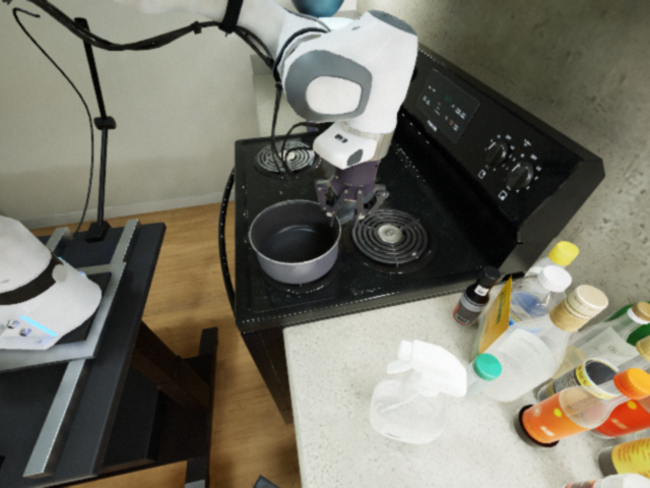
Q: does the clear spray bottle at 395,408 sit closer to the lens than the oven door at 277,393 does
[1] Yes
[2] No
A: [1] Yes
Q: How far is it from the sauce bottle at 585,402 over to the point at 370,447?
[1] 157 mm
[2] 313 mm
A: [2] 313 mm
Q: Tell me how far into the scene the point at 370,447 sits, measured from the camera.
[1] 490 mm
[2] 820 mm
A: [1] 490 mm
Q: Out of the sauce bottle at 585,402 and the point at 587,81, which one is the farther away?
[1] the point at 587,81
[2] the sauce bottle at 585,402
A: [1] the point at 587,81
Q: How far back from the lens is the grey pot at 283,233?
[1] 444 mm
[2] 739 mm
A: [2] 739 mm
